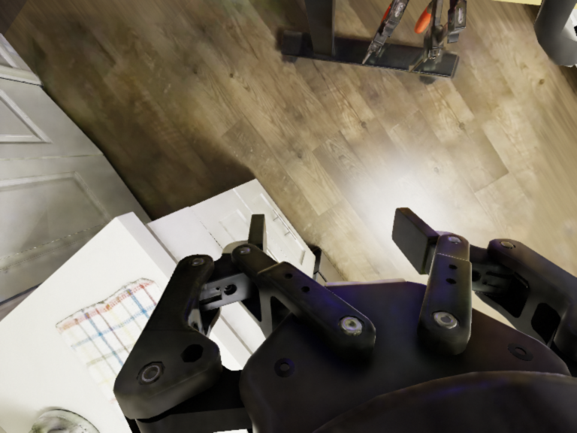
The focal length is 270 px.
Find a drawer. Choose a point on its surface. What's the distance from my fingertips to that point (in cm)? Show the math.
Where the fingertips would meet: pixel (327, 218), depth ≈ 17.0 cm
Drawer: pixel (301, 250), depth ≈ 116.4 cm
Forward = object depth − fingertip depth = 116.4 − 17.0 = 99.4 cm
Right of the fingertips ≈ 3.2 cm
Down from the fingertips ≈ 14.7 cm
Total distance = √(forward² + right² + down²) = √(99.4² + 3.2² + 14.7²) = 100.5 cm
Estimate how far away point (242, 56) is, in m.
1.188
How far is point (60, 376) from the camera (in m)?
0.546
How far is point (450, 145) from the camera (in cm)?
114.4
